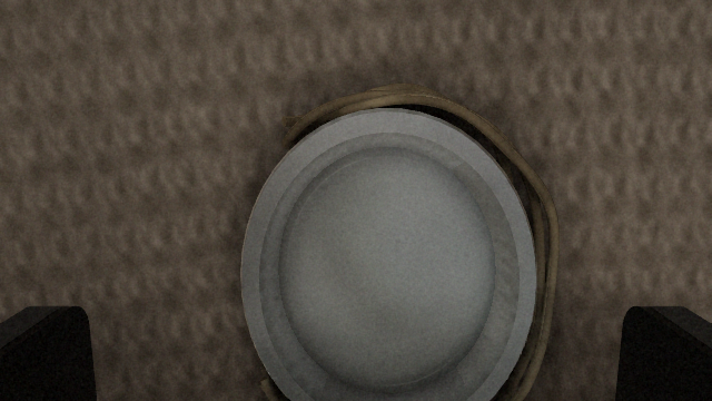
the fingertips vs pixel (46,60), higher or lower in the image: Lower.
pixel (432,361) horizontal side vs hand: Right.
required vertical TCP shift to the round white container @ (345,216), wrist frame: Up 1.7 cm.
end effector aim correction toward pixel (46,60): Left 6.7 cm and up 5.0 cm.
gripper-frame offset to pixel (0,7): Left 7.5 cm, up 6.1 cm and forward 3.2 cm.
